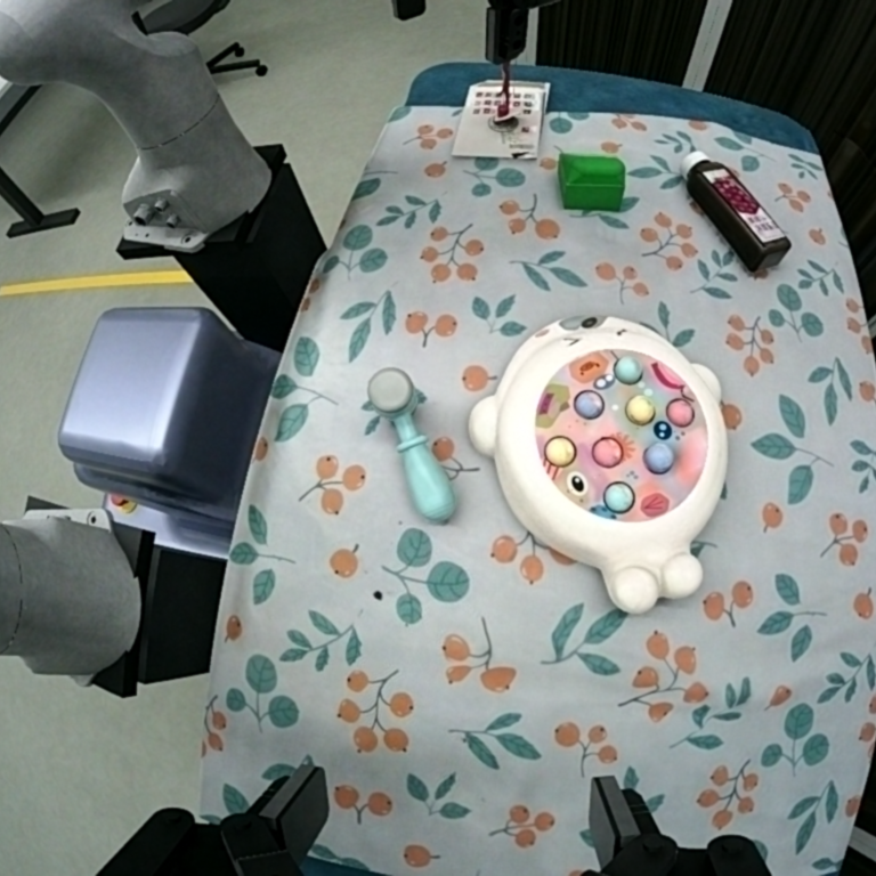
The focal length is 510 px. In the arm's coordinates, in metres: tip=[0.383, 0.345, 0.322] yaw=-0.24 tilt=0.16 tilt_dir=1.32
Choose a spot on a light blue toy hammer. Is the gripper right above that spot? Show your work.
Light blue toy hammer: pixel (423, 479)
Going straight down, the gripper lands at: (483, 676)
Gap right in the picture ≈ -0.048 m
Gap up in the picture ≈ 0.158 m
Picture right, in the arm's axes = (cos(yaw), sin(yaw)) = (cos(-0.24), sin(-0.24)) = (0.971, -0.238)
Picture up, in the arm's axes = (-sin(yaw), cos(yaw)) = (0.238, 0.971)
Move = gap right × picture right + gap up × picture up = -0.048 × (0.971, -0.238) + 0.158 × (0.238, 0.971) = (-0.009, 0.165) m
Goal = tip + move = (0.383, 0.345) + (-0.009, 0.165) = (0.374, 0.510) m
Distance to move = √((-0.009)² + 0.165²) = 0.165 m
Lined up (within 0.02 m)? 0.165 ≥ 0.02, so no
